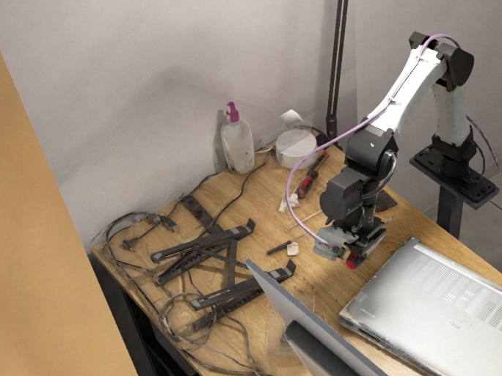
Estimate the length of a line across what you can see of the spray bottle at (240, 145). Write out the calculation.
Actual size ≈ 6.6 cm
Opposite edges: (223, 148), (253, 143)
Apparent size = √((253 − 223)² + (148 − 143)²) = 30 px
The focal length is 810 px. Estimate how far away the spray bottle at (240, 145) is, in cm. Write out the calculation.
Depth = focal length × actual size / apparent size = 810 × 6.6 / 30 = 178.2 cm
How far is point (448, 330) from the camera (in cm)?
156.4
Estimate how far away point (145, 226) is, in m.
1.79
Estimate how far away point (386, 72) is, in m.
2.15
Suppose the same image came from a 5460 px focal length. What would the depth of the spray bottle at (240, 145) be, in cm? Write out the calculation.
Depth = focal length × actual size / apparent size = 5460 × 6.6 / 30 = 1201.2 cm
